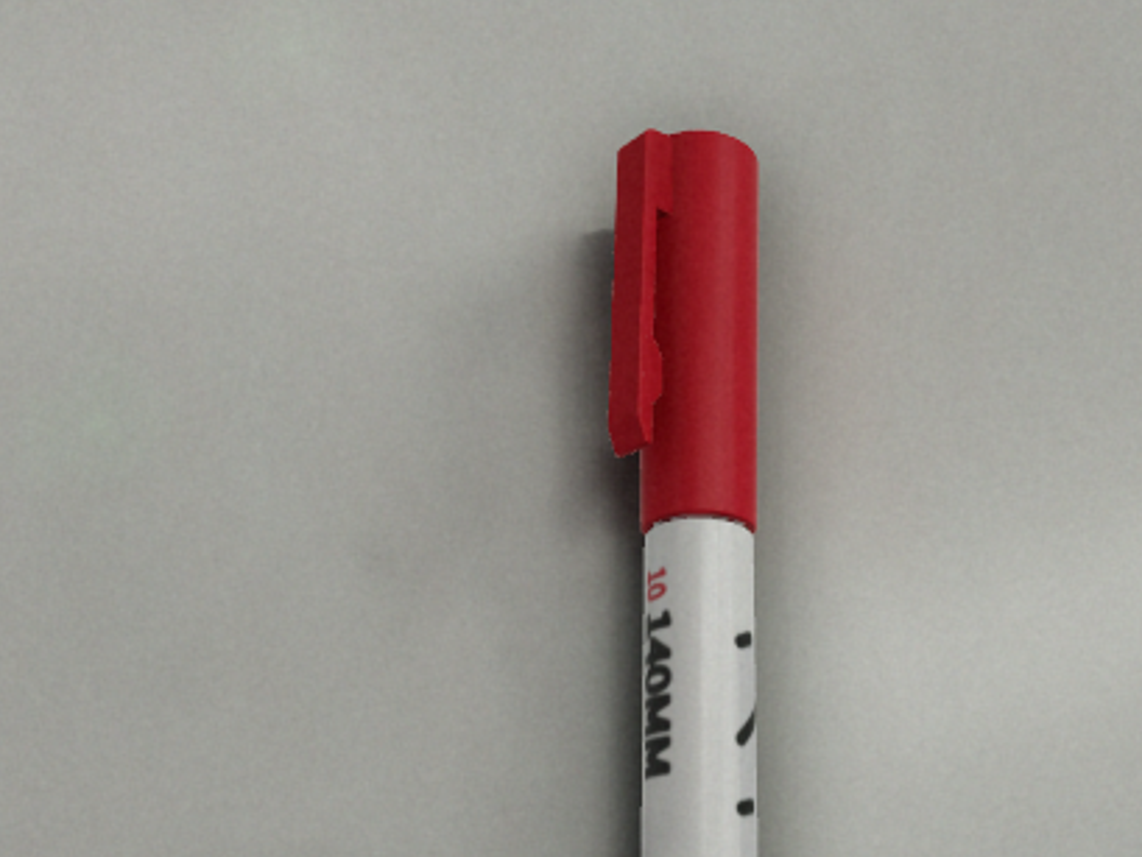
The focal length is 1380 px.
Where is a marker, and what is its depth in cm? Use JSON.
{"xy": [705, 456], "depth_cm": 12.5}
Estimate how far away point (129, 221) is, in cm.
14.7
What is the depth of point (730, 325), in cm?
12.9
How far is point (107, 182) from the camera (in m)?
0.148
